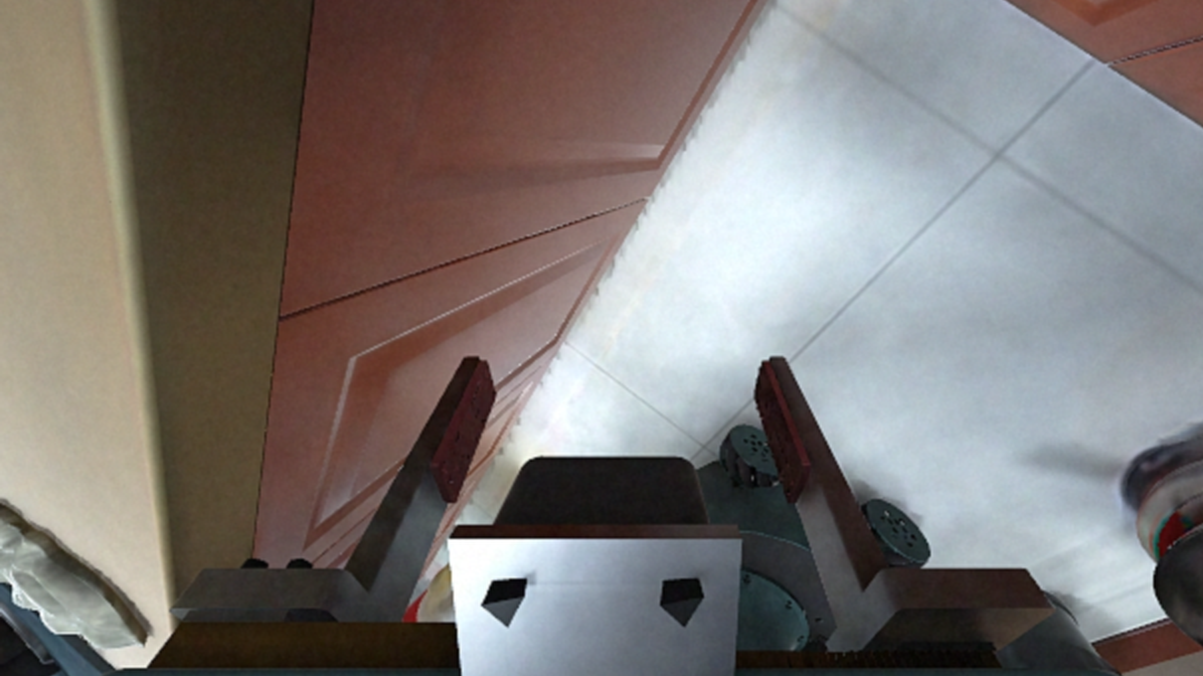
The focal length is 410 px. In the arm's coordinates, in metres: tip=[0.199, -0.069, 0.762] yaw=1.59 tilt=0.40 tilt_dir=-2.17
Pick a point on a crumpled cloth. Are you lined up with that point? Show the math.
Crumpled cloth: at (28, 573)
Spot straight below the gripper: (760, 191)
Gap right in the picture ≈ -0.386 m
Gap up in the picture ≈ -0.180 m
Picture right, in the arm's axes = (cos(yaw), sin(yaw)) = (cos(1.59), sin(1.59)) = (-0.019, 1.000)
Picture up, in the arm's axes = (-sin(yaw), cos(yaw)) = (-1.000, -0.019)
Move = gap right × picture right + gap up × picture up = -0.386 × (-0.019, 1.000) + (-0.180) × (-1.000, -0.019) = (0.187, -0.383) m
Target = tip + move = (0.199, -0.069) + (0.187, -0.383) = (0.386, -0.452) m
Distance to move = √(0.187² + (-0.383)²) = 0.426 m
Lined up (within 0.02 m)? 0.426 ≥ 0.02, so no
